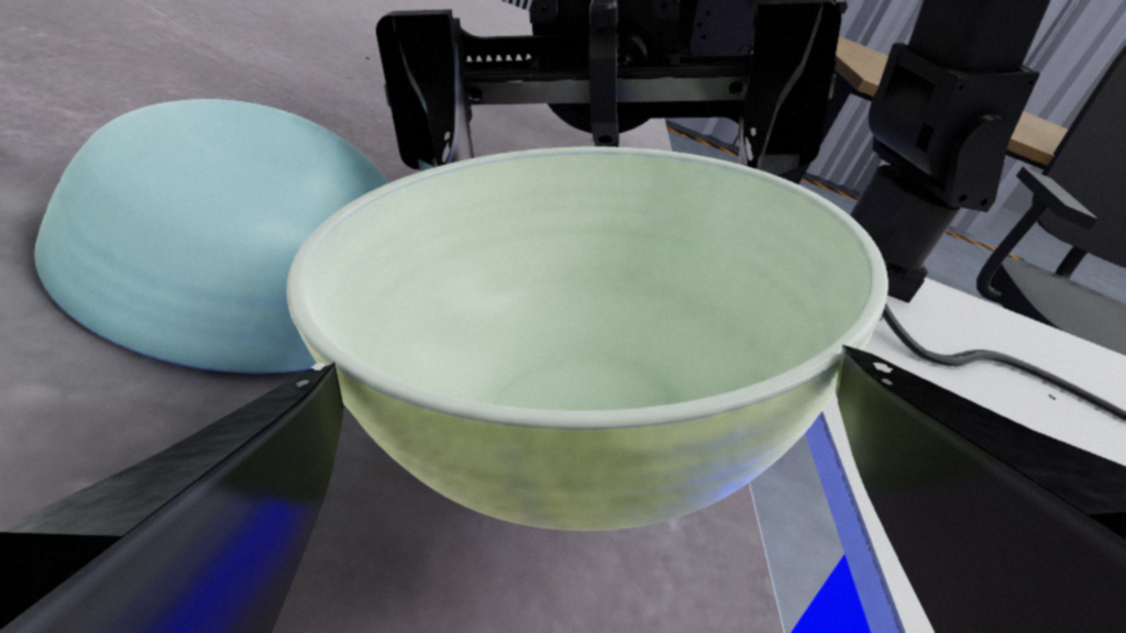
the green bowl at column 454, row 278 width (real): 10.6 cm
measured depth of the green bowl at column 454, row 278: 22.7 cm
